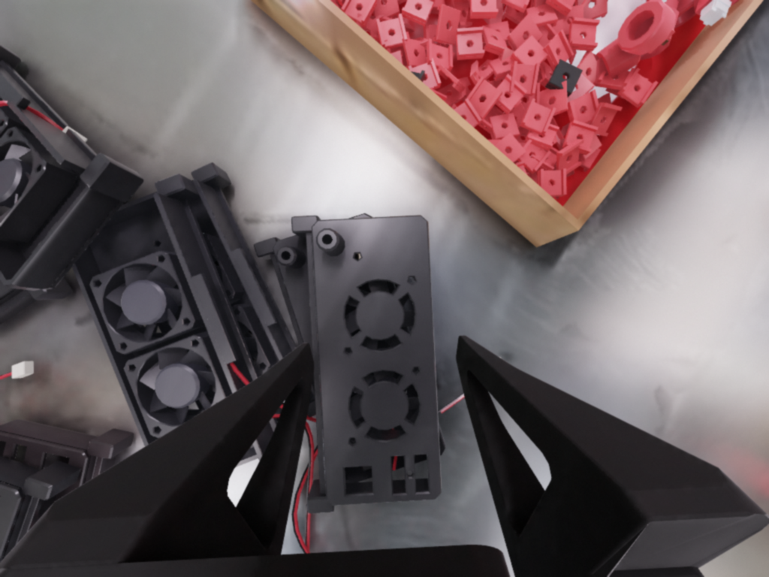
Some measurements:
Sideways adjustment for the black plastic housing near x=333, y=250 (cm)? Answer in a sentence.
The left/right gap between the gripper fingers and the black plastic housing near x=333, y=250 measures 2.1 cm left.
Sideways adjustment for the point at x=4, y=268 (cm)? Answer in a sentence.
The left/right gap between the gripper fingers and the point at x=4, y=268 measures 15.4 cm left.
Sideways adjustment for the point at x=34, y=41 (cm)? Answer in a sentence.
The left/right gap between the gripper fingers and the point at x=34, y=41 measures 19.8 cm left.
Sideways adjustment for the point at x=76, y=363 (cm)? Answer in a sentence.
The left/right gap between the gripper fingers and the point at x=76, y=363 measures 17.9 cm left.
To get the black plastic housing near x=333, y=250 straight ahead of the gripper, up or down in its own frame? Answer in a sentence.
In the gripper's own frame, pointing straight at the black plastic housing near x=333, y=250 requires the gripper to move up.
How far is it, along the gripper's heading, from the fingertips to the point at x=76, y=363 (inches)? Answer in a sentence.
Looking down the gripper's axis, the fingertips are behind the point at x=76, y=363 by 1.1 in.
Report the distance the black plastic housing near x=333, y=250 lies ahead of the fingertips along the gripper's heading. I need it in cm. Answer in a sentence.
To be level with the black plastic housing near x=333, y=250, the gripper must still advance 1.6 cm.
